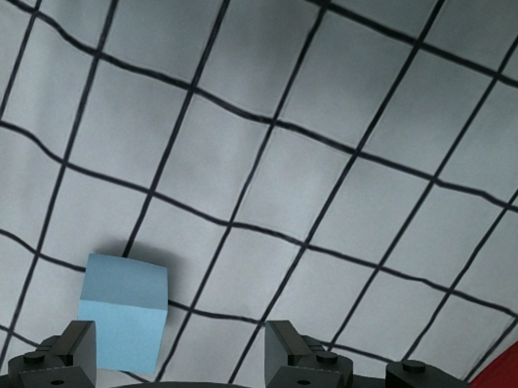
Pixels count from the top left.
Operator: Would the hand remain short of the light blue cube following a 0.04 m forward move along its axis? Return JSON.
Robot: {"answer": true}
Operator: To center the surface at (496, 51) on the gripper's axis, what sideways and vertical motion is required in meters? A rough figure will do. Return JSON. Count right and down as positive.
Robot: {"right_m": 0.12, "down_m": -0.10}
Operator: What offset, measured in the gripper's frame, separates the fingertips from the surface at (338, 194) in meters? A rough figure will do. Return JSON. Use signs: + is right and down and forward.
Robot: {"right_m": 0.07, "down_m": -0.04, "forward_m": 0.08}
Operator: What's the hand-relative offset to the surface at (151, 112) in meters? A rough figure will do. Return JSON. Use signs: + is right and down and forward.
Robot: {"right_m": -0.01, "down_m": -0.08, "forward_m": 0.07}
